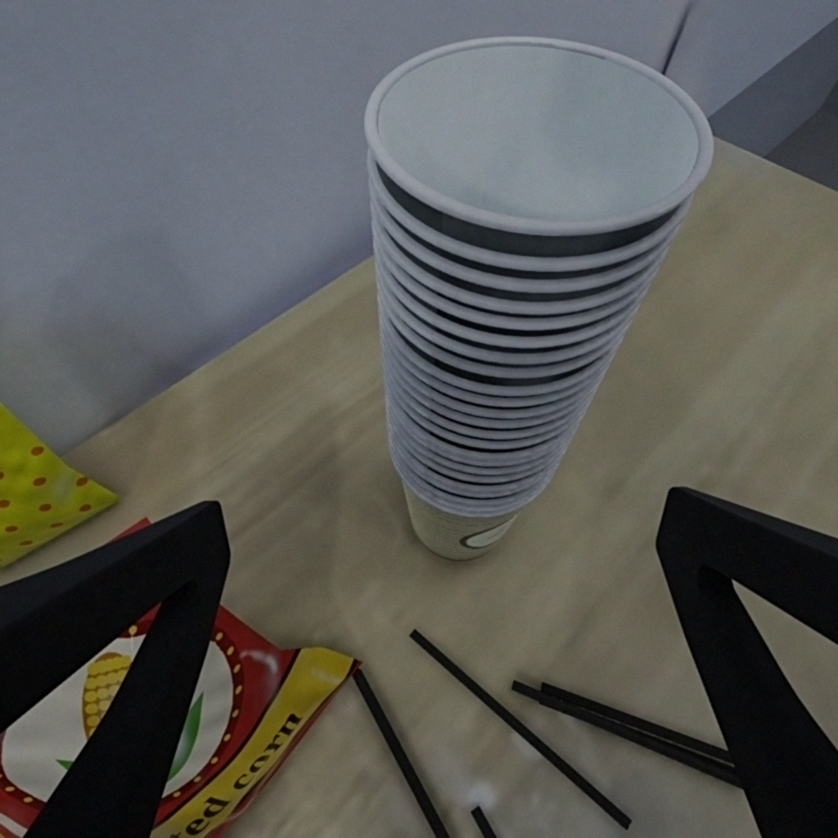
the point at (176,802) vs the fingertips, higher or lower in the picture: Lower.
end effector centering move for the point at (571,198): Right 40mm / up 50mm.
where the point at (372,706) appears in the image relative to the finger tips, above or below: Below.
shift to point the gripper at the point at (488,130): Right 15mm / up 68mm.
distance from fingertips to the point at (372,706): 186mm.
